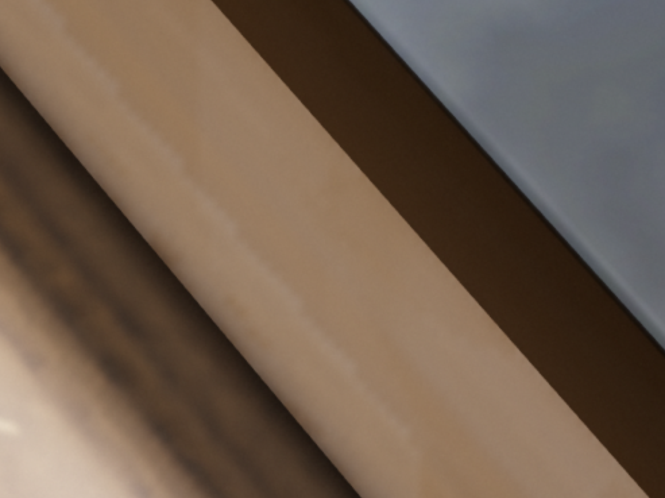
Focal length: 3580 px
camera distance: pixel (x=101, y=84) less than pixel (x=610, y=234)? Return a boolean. False
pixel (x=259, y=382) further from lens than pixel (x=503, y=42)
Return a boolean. True
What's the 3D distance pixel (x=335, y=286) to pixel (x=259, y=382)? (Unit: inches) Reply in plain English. A string stretched from pixel (x=335, y=286) to pixel (x=259, y=382) would measure 1.4 in.
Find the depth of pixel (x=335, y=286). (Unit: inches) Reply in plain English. The photo places pixel (x=335, y=286) at a depth of 14.9 in.
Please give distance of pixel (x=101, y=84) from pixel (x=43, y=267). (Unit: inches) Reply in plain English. The estimated distance from pixel (x=43, y=267) to pixel (x=101, y=84) is 1.0 in.
